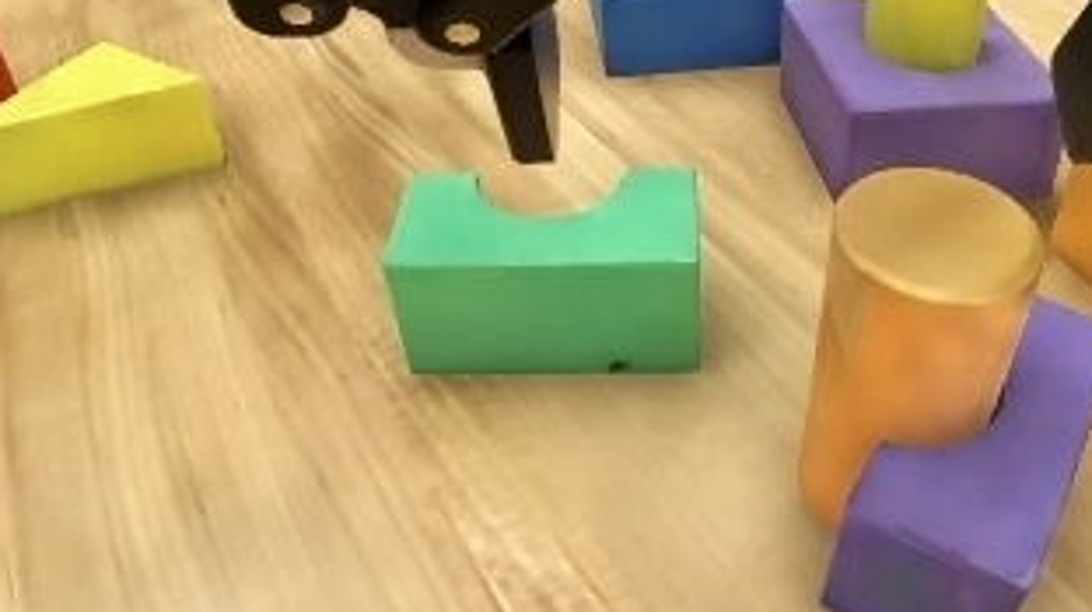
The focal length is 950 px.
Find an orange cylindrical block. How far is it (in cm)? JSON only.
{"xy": [953, 299], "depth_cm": 15.0}
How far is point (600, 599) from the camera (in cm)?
19.6
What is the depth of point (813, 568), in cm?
20.0
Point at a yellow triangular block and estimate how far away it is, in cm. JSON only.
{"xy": [85, 103], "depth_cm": 28.8}
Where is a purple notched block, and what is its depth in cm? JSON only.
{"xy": [939, 599], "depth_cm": 16.7}
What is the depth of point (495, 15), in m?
0.10
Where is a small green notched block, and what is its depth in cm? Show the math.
Position in the image: (579, 319)
Edges: (382, 271), (699, 271)
Apparent size = 699 - 382 = 317 px
True size ≈ 7.4 cm
Distance = focal length · true size / apparent size = 950 · 7.4 / 317 = 22.2 cm
